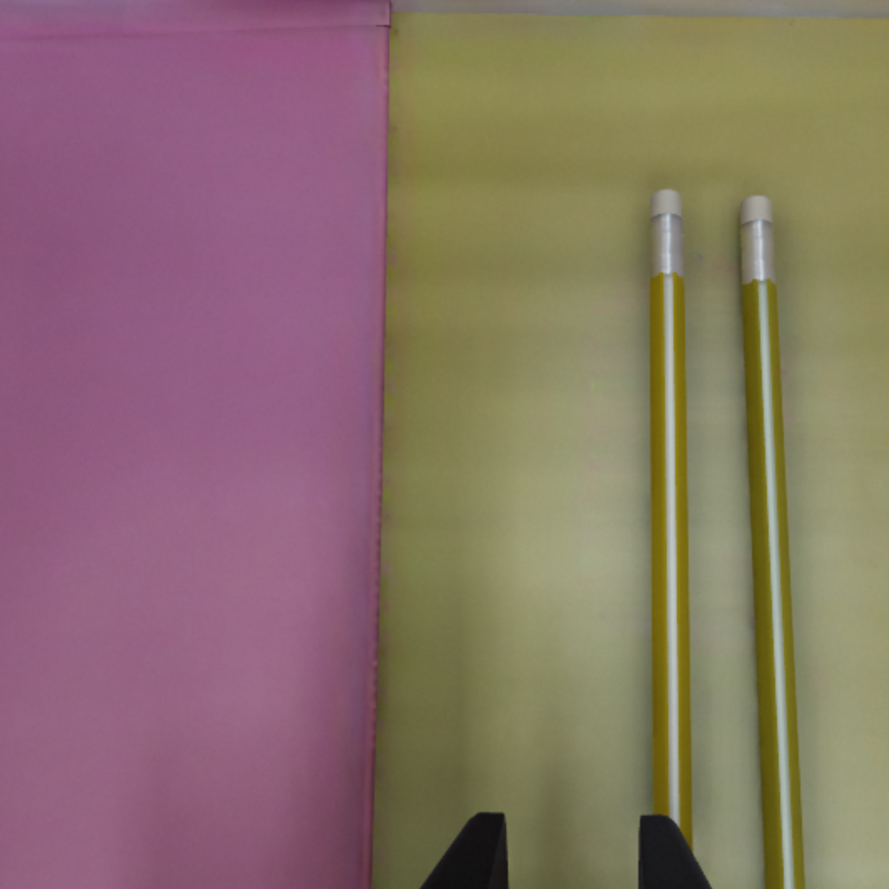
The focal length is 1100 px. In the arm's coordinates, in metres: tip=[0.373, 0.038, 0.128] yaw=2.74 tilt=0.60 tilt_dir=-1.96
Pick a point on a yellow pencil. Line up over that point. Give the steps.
Yellow pencil: pixel (669, 731)
Going straight down, the gripper lands at: (592, 744)
Error right in the image ≈ 0.015 m
Error up in the image ≈ 0.003 m
Image right, in the arm's axes = (cos(yaw), sin(yaw)) = (cos(2.74), sin(2.74)) = (-0.920, 0.391)
Image up, in the arm's axes = (-sin(yaw), cos(yaw)) = (-0.391, -0.920)
Move = error right * image right + error up * image up = 0.015 * (-0.920, 0.391) + 0.003 * (-0.391, -0.920) = (-0.015, 0.003) m
New position = tip + move = (0.373, 0.038) + (-0.015, 0.003) = (0.358, 0.041) m
Distance to move = sqrt((-0.015)^2 + 0.003^2) = 0.015 m
Lined up already (within 0.02 m)? 0.015 < 0.02, so yes
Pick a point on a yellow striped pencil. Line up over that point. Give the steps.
Yellow striped pencil: pixel (772, 639)
Going straight down, the gripper lands at: (592, 744)
Error right in the image ≈ 0.035 m
Error up in the image ≈ 0.020 m
Image right, in the arm's axes = (cos(yaw), sin(yaw)) = (cos(2.74), sin(2.74)) = (-0.920, 0.391)
Image up, in the arm's axes = (-sin(yaw), cos(yaw)) = (-0.391, -0.920)
Move = error right * image right + error up * image up = 0.035 * (-0.920, 0.391) + 0.020 * (-0.391, -0.920) = (-0.040, -0.005) m
New position = tip + move = (0.373, 0.038) + (-0.040, -0.005) = (0.333, 0.033) m
Distance to move = sqrt((-0.040)^2 + (-0.005)^2) = 0.040 m
Lined up already (within 0.02 m)? 0.040 >= 0.02, so no
